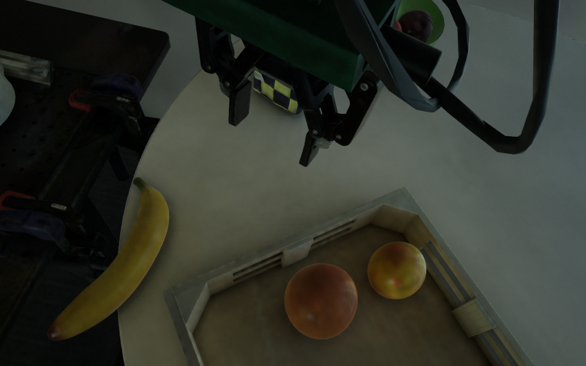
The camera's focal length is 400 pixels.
What's the length of the vector from the spot at pixel (2, 142) to the yellow banana at pixel (111, 290)? Measure in m. Round it.

0.33

Camera distance of the spot at pixel (315, 68)? Measure in m. Round it.

0.15

Estimate depth: the yellow banana at pixel (111, 290). Measure in m. Round it.

0.38

For the log: distance between the spot at pixel (315, 68) and the orange fruit at pixel (332, 301)? Measure in m. Round it.

0.25

Checking: how far is the spot at pixel (475, 293) from my camera right now? Measure in m. Round it.

0.40

